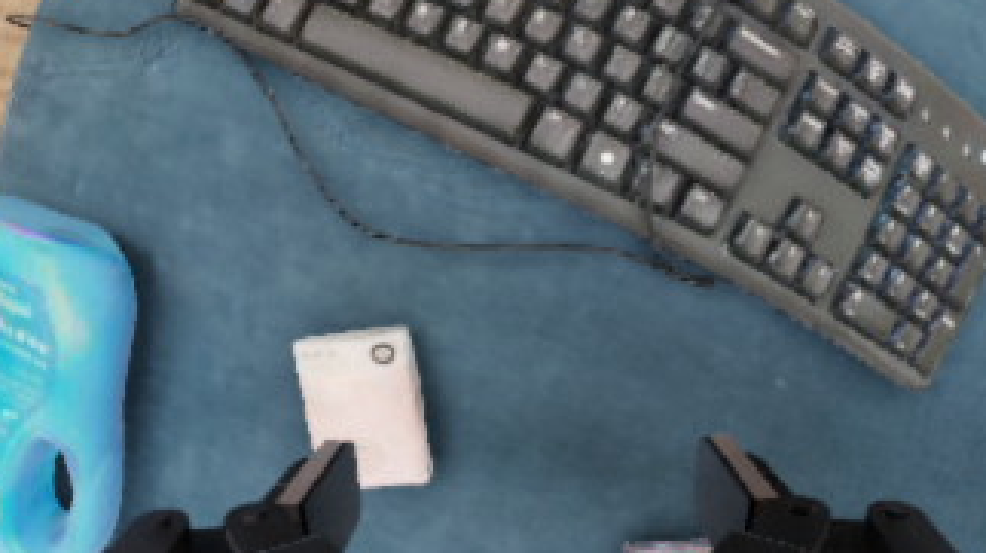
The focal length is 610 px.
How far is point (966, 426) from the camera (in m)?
0.294
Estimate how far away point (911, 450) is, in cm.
29.7
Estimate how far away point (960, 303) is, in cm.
25.8
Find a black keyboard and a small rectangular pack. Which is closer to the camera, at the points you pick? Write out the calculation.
Black keyboard: at (471, 41), depth ≈ 23.9 cm
Small rectangular pack: at (380, 371), depth ≈ 26.4 cm
Comparison: 23.9 < 26.4
Closer: black keyboard
